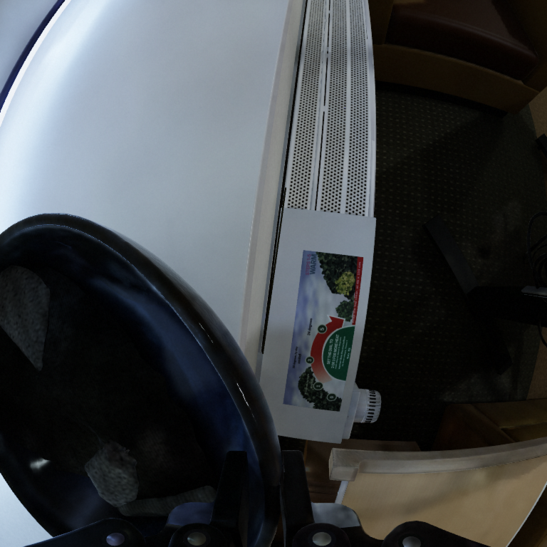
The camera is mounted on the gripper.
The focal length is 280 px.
**Does the point at 178,159 appear closer to the camera than the point at 523,423 in this picture? Return a boolean.**
true

**Does the point at 414,490 appear closer to the camera than the point at 251,518 in this picture? Return a boolean.**
false

**Does the point at 147,0 appear closer to the camera than the point at 260,74 in this picture? Return a boolean.**
false

**Let me know the depth of the point at 126,19. (in centimetres) Roughly is fine.**
22 centimeters from the camera.

**Judging from the image, how far is the point at 178,159 from the point at 414,490 in centimetres? Roughly is fine.**
About 41 centimeters apart.

**Length of the straight line joining the point at 260,74 and the point at 126,19 in centimetres? Roughly is fine.**
Somewhere around 24 centimeters.

